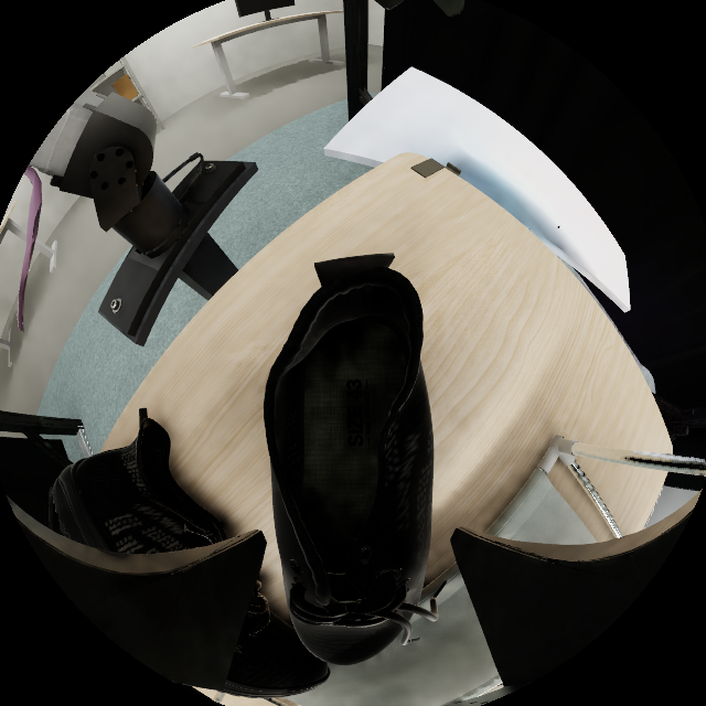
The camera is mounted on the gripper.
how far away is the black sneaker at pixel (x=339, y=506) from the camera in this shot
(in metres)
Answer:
0.146 m
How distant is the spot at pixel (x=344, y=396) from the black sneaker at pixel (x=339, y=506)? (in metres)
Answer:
0.073 m
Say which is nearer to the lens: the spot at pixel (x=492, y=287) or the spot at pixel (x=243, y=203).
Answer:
the spot at pixel (x=492, y=287)
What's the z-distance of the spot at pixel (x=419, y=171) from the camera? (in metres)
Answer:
0.225 m
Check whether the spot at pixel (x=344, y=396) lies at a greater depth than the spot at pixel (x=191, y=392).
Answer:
no
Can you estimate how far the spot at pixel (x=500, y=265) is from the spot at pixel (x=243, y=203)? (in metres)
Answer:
1.198 m
